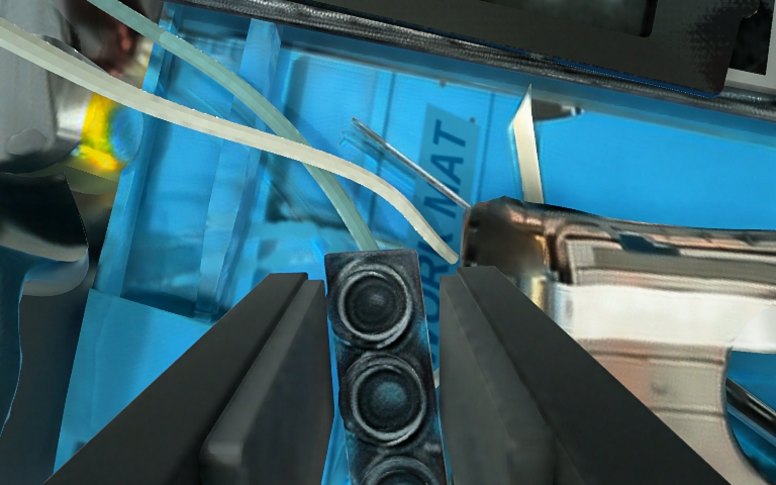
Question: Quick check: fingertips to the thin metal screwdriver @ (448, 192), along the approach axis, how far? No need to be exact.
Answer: approximately 7 centimeters

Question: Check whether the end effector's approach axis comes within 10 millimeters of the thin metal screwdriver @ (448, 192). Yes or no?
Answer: no

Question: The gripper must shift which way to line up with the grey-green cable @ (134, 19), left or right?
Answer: left

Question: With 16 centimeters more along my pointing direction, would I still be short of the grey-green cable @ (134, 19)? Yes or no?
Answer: no

